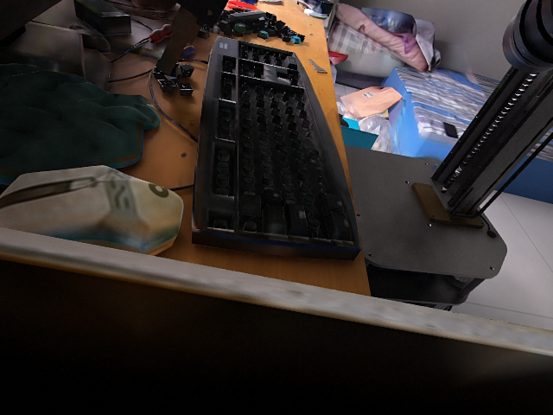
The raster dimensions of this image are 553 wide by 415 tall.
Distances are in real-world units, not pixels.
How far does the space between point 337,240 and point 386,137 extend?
6.200ft

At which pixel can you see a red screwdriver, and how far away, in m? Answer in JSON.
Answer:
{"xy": [165, 31], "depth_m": 0.499}

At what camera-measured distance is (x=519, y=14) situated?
306 mm

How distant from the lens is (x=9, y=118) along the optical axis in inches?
11.06

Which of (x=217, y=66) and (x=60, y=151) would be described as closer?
(x=60, y=151)

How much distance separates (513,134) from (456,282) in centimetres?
46.5

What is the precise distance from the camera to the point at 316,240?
26.7 cm

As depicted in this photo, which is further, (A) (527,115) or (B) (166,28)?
(A) (527,115)

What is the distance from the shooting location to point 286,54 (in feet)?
1.911

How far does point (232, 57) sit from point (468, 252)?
0.822 metres

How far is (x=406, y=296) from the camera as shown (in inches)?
37.05

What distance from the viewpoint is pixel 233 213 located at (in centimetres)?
27.0

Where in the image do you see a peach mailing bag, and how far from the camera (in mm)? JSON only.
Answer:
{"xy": [366, 105], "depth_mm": 2153}

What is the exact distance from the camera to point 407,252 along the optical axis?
33.96 inches

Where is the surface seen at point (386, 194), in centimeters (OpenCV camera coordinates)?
(34.6, -4.2, 103.1)

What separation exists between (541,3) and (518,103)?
2.235 feet

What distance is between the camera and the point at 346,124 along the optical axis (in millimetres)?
1807

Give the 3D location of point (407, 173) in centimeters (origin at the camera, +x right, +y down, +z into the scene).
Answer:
(46.0, -12.0, 115.2)

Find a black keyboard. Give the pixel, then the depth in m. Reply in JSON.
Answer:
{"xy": [251, 138], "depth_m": 0.362}
